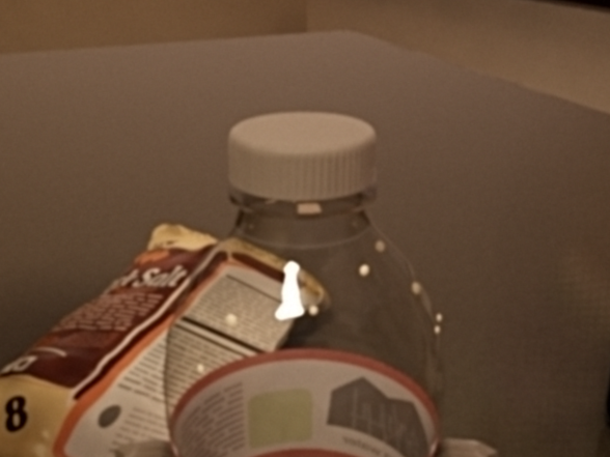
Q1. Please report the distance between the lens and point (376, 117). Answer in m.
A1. 1.162 m, roughly.

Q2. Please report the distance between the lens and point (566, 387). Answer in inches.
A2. Looks like 20.6 in.

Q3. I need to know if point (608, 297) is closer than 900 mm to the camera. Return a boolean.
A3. True

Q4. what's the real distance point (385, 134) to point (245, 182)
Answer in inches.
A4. ~37.1 in

